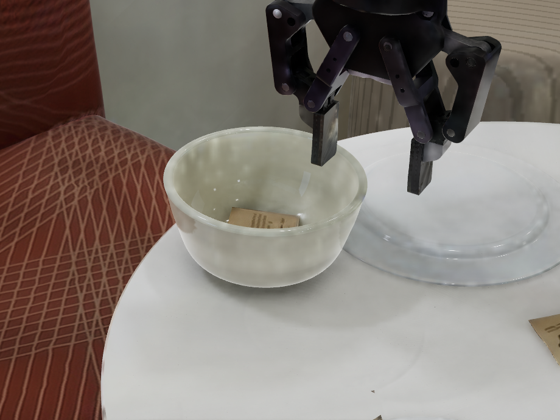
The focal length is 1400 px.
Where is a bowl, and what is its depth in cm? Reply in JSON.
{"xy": [269, 152], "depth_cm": 95.8}
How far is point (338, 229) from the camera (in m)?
0.871
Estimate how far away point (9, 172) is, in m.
1.516
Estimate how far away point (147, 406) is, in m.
0.800
